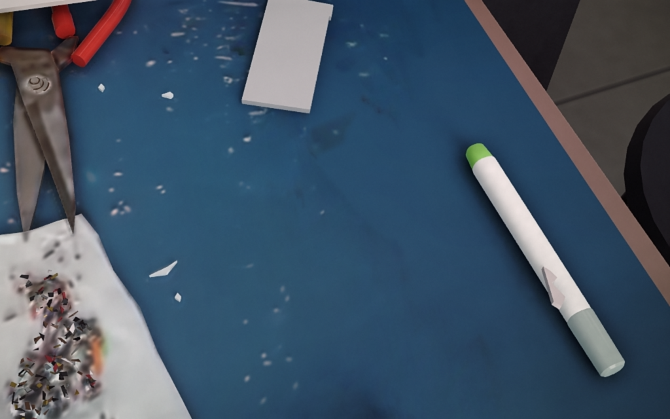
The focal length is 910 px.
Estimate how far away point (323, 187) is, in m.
0.425
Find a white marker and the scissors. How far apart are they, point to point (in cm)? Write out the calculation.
White marker: at (568, 300), depth ≈ 38.5 cm
Scissors: at (39, 139), depth ≈ 42.3 cm
Offset in the image plane ≈ 24.7 cm
Depth offset = 42.3 − 38.5 = 3.8 cm
Total distance = √(offset in the image plane² + depth offset²) = √(24.7² + 3.8²) = 25.0 cm
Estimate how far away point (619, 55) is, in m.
1.520
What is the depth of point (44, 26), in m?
0.473
